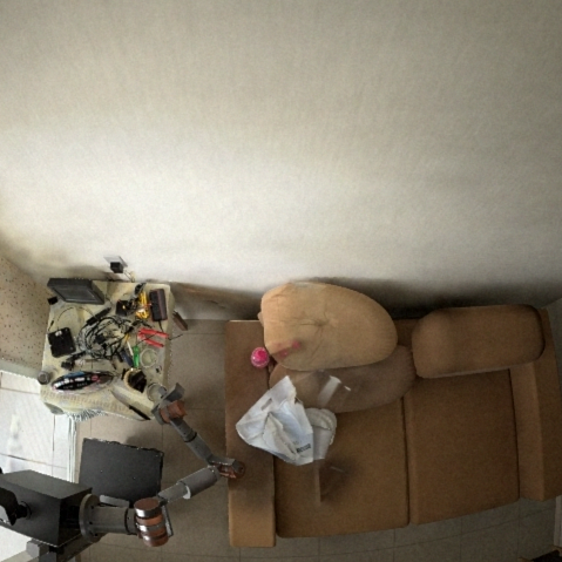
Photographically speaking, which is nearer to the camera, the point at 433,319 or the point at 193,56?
the point at 193,56

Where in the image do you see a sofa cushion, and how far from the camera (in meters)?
[342, 319], 1.848 meters

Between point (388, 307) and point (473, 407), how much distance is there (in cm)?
82.2

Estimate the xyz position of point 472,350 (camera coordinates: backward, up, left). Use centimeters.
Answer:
(-178.9, -34.4, -92.2)

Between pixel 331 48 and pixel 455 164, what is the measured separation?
55.1 cm

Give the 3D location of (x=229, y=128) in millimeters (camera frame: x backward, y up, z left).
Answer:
(-885, 353, 118)

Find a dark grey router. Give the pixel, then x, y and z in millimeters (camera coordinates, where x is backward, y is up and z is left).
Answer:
(95, 296), at (-1732, -81, 853)

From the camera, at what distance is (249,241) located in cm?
149.1

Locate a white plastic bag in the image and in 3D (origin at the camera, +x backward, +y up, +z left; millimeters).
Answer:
[271, 430], at (-1790, -691, 36)

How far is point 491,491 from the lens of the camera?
1.961 metres

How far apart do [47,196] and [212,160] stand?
58.4 cm

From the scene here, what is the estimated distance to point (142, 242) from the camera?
1.476m

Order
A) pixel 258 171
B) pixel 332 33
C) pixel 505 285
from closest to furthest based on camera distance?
1. pixel 332 33
2. pixel 258 171
3. pixel 505 285

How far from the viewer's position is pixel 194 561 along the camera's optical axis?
2141 millimetres

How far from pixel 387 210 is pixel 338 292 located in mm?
637

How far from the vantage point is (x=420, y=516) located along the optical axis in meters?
1.912

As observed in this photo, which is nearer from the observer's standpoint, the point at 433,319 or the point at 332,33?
the point at 332,33

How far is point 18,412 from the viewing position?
237.6 cm

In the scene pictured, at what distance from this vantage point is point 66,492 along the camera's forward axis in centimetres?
112.7

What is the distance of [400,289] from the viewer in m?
2.121
